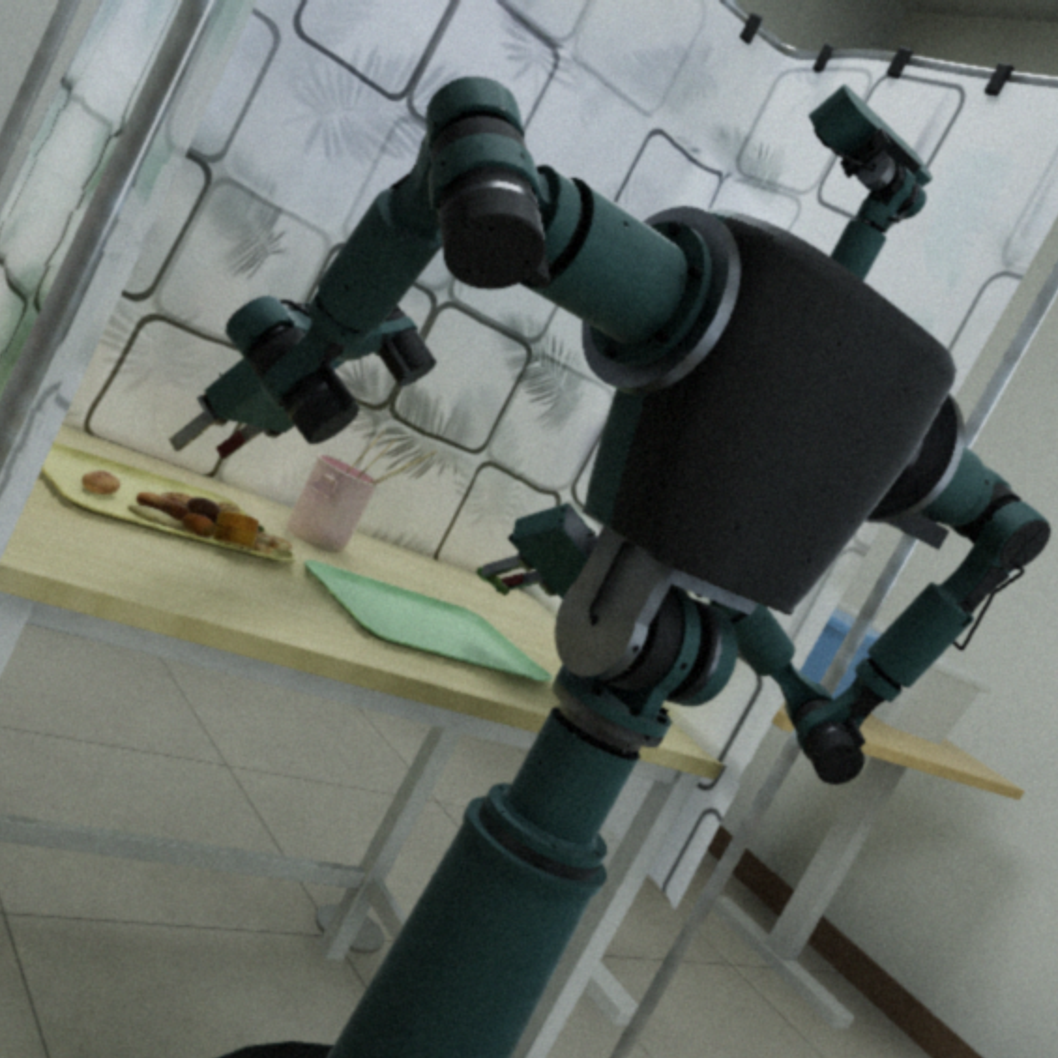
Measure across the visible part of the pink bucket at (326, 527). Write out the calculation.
Real span: about 9.1 cm
Edge pixels: (301, 490), (361, 520)
Apparent span = sqrt((361 - 301)^2 + (520 - 490)^2) = 67 px
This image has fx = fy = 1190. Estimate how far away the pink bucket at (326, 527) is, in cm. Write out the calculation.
Distance = focal length * real span / apparent span = 1190 * 9.1 / 67 = 161.6 cm
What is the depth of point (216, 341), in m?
1.647
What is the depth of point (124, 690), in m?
2.746
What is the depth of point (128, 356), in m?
1.587
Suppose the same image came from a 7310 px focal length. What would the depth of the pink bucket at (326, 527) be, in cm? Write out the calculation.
Distance = focal length * real span / apparent span = 7310 * 9.1 / 67 = 992.9 cm
